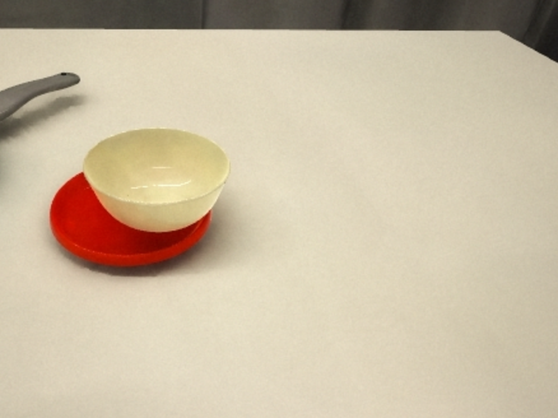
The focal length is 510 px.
> I'd like to know the width of the small cream bowl at pixel (185, 186).
roughly 3.0 inches
> How far from the camera would you say the small cream bowl at pixel (185, 186) is?
The depth is 12.6 inches.
